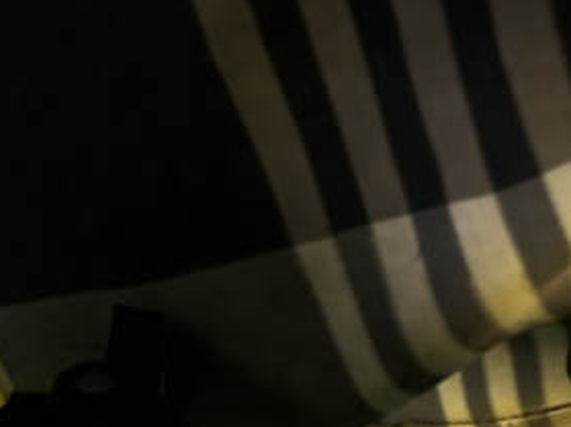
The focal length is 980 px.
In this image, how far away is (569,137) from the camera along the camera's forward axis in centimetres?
11.3

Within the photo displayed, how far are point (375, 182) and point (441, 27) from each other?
2.1cm

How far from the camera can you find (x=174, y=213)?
131mm

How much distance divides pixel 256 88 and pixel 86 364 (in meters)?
0.040

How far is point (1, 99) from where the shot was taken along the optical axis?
0.437ft

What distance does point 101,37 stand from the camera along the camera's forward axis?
119mm

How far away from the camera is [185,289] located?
0.450 feet

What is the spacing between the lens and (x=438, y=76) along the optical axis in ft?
0.373

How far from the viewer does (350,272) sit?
5.09 inches

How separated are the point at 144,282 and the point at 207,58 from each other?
0.036 metres

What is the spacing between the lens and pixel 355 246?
0.127 m

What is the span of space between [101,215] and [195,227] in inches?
0.53

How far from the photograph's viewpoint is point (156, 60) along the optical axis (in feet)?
0.390

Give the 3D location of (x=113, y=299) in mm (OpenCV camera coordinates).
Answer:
(-25, 13, 142)

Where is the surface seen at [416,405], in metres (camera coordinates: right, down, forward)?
(0.031, 0.045, 0.233)

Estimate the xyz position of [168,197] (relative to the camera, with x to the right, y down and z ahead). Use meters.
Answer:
(-0.015, -0.002, 0.130)

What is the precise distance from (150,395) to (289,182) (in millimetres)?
33

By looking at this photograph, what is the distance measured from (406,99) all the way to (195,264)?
3.8 centimetres
